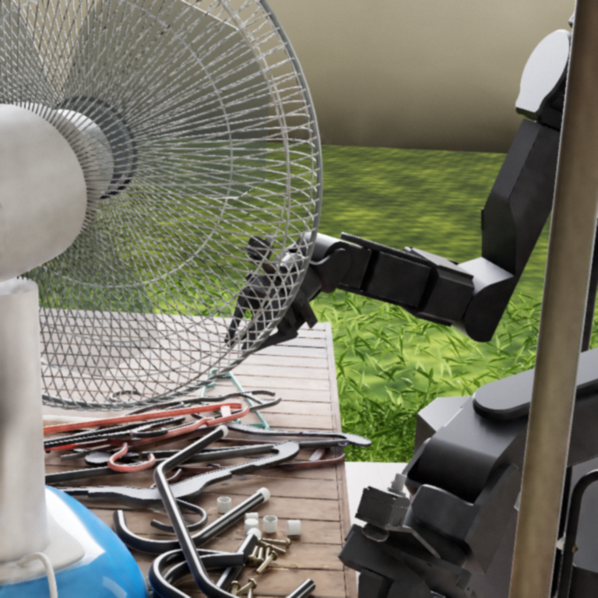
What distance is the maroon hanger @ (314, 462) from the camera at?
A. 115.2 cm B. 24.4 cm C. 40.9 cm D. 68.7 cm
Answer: A
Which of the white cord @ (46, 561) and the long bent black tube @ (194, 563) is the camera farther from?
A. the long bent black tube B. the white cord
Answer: A
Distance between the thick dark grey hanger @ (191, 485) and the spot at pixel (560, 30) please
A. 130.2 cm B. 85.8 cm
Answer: B
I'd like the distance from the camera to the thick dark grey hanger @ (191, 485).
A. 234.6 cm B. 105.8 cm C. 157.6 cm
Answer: B
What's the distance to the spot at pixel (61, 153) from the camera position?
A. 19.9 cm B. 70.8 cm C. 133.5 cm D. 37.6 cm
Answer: B
